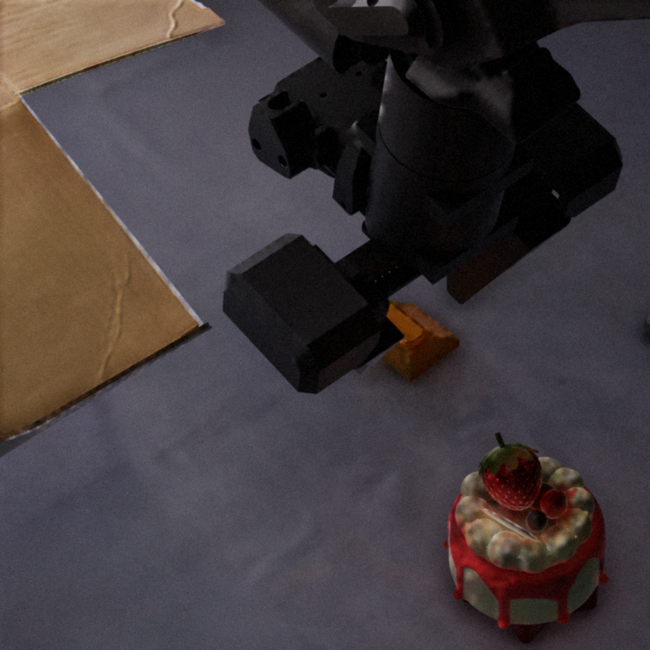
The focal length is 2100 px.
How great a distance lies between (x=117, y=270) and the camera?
0.83m

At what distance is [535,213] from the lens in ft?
3.08

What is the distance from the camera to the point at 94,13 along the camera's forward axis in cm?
92.1

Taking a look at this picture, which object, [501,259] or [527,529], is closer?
[527,529]

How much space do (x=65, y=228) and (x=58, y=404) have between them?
0.259 ft

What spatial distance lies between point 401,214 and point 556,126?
104 mm

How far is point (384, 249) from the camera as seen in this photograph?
2.927 feet

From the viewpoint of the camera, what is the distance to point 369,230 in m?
0.90

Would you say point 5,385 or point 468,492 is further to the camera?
point 468,492

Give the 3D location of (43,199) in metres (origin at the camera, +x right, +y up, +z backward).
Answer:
(-0.113, 0.050, -0.844)

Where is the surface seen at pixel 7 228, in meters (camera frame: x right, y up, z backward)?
(-0.126, 0.038, -0.835)

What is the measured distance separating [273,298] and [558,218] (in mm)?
150

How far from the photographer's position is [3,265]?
82.6 cm

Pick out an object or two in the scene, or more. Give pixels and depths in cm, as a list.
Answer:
- strawberry cake (529,518): 84.1 cm

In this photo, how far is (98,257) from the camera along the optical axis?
0.83 meters

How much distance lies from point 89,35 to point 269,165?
0.10 metres

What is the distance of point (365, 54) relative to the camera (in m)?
0.84
